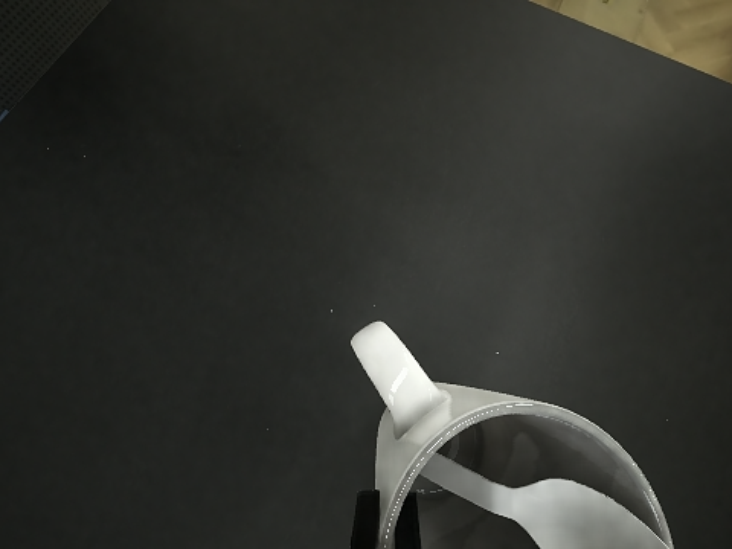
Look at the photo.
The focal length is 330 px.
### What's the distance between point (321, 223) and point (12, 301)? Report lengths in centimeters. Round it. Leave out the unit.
24

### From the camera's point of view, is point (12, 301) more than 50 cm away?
No

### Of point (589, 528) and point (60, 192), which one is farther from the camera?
point (60, 192)

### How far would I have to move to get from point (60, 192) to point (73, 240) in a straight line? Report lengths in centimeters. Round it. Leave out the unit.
5

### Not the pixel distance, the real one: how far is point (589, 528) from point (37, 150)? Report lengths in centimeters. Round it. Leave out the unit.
45

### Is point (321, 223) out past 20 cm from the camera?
Yes

